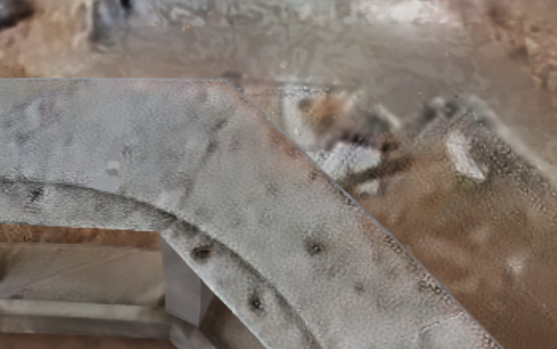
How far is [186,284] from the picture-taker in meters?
0.838

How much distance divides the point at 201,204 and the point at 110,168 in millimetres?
42

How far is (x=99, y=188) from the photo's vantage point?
627 millimetres

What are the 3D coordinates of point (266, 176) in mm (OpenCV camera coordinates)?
(-5, 1, 639)

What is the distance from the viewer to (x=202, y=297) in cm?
86.9

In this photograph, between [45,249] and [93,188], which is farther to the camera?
[45,249]

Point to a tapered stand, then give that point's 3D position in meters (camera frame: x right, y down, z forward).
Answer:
[319,314], at (0.017, 0.059, 0.617)

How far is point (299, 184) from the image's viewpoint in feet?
2.099

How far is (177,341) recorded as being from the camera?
3.145 feet

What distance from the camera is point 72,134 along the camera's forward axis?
0.635 metres

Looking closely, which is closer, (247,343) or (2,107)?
(2,107)

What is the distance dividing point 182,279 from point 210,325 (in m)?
0.133

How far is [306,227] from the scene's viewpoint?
63.2cm

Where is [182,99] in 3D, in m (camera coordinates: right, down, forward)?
(-0.043, -0.033, 0.649)

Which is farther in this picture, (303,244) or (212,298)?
(212,298)

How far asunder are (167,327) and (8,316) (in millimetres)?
102

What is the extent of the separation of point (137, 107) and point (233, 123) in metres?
0.043

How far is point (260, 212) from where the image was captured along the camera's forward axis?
0.632 m
